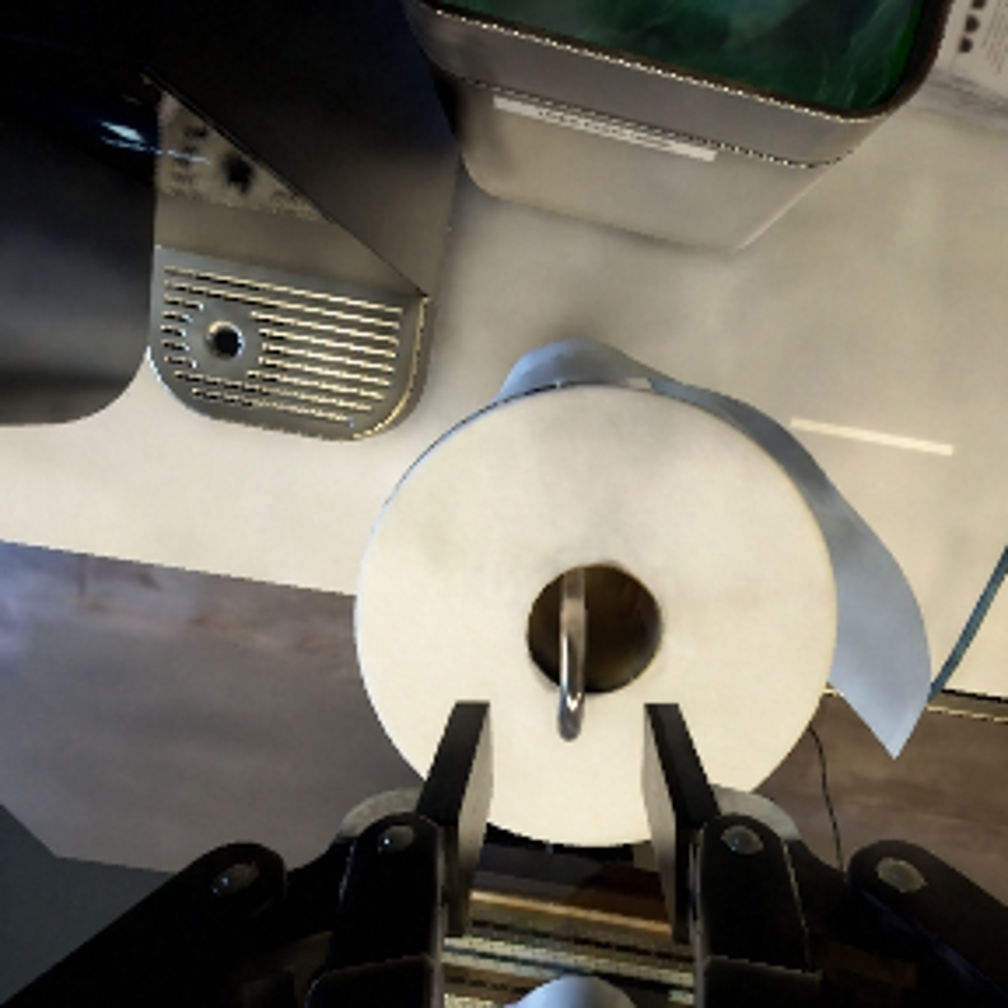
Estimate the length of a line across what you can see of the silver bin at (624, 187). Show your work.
Physical size ≈ 21.1 cm
Edge pixels: (448, 124), (786, 207)
Size in the image = sqrt((786 - 448)^2 + (207 - 124)^2) = 348 px
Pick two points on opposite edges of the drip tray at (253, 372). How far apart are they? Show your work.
Physical size ≈ 11.7 cm
Edge pixels: (268, 429), (298, 273)
Size in the image = sqrt((298 - 268)^2 + (429 - 273)^2) = 159 px
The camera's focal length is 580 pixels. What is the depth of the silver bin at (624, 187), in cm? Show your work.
Distance = focal length * physical size / size in the image = 580 * 21.1 / 348 = 35.2 cm
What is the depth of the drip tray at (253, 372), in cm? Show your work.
Distance = focal length * physical size / size in the image = 580 * 11.7 / 159 = 42.7 cm
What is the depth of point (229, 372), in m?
0.431
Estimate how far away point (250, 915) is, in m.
0.069
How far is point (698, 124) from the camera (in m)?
0.278
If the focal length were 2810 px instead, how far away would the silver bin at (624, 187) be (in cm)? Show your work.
Distance = focal length * physical size / size in the image = 2810 * 21.1 / 348 = 170.4 cm
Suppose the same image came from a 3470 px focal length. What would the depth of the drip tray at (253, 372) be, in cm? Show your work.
Distance = focal length * physical size / size in the image = 3470 * 11.7 / 159 = 255.3 cm
